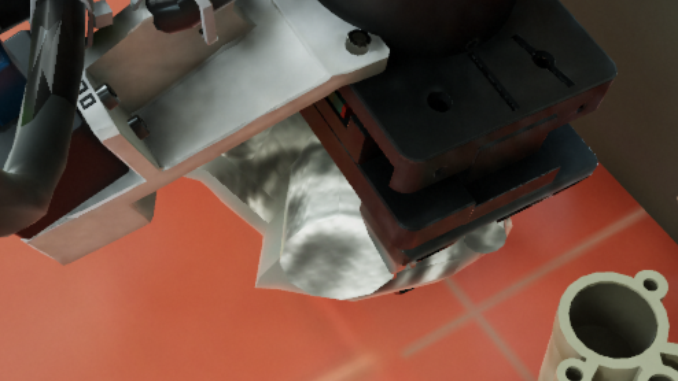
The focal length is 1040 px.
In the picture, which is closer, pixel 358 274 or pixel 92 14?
pixel 92 14

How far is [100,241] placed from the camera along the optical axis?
9.72 inches

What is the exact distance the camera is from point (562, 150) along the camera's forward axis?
0.27 meters

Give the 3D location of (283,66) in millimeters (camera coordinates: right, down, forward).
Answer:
(-12, -27, 230)

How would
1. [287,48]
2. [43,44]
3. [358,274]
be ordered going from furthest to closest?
1. [358,274]
2. [287,48]
3. [43,44]

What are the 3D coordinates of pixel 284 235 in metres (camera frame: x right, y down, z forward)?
(-0.015, 0.012, 0.282)

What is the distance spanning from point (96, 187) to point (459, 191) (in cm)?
8.2

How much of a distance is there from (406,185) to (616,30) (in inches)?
5.01

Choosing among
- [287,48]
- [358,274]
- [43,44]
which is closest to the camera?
[43,44]

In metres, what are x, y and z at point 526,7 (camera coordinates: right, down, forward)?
(0.046, -0.045, 0.255)

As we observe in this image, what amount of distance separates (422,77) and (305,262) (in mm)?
69

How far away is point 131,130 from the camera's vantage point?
22.6cm

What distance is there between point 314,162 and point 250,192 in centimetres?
2.6

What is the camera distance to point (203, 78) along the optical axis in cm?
23.5

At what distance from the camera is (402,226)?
0.774ft

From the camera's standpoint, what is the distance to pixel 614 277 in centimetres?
26.9

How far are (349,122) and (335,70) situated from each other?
0.052 feet

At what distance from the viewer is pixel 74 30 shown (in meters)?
0.20

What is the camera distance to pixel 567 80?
0.24 metres

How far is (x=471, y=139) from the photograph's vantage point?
229 mm

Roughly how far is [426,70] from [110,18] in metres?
0.07

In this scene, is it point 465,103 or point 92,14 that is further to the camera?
point 465,103

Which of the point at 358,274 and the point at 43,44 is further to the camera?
the point at 358,274
